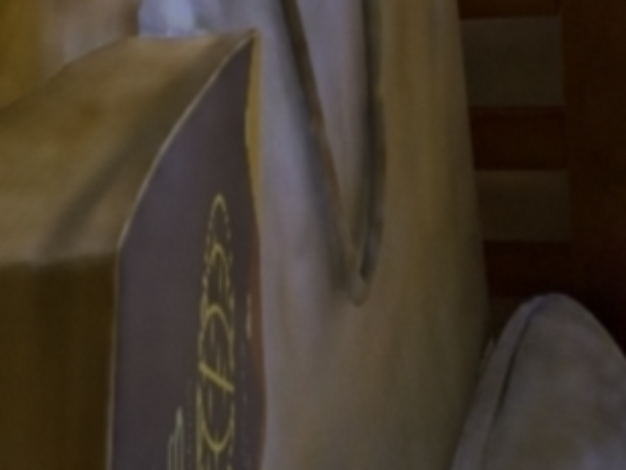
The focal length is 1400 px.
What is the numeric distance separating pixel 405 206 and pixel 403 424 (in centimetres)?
11.4

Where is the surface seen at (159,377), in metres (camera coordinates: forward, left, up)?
(0.145, 0.016, -0.015)

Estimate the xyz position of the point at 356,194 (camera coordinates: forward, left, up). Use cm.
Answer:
(54.4, -1.6, 1.5)

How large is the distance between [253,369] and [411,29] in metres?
0.35

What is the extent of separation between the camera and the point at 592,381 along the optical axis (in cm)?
79.5

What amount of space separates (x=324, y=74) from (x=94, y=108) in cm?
29.9

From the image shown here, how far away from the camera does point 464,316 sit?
0.78 metres

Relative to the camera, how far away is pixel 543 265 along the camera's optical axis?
0.85 m

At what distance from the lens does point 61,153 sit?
0.14 meters

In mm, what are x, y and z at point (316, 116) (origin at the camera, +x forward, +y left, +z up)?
(458, -1, 37)

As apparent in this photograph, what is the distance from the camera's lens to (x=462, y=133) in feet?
2.40

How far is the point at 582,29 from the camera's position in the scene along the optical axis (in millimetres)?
724

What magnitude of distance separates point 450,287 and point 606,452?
133 millimetres

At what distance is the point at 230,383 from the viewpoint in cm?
23.5

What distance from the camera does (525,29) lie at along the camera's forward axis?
0.86 meters

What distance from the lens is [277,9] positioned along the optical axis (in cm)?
42.6

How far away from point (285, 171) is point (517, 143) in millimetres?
351
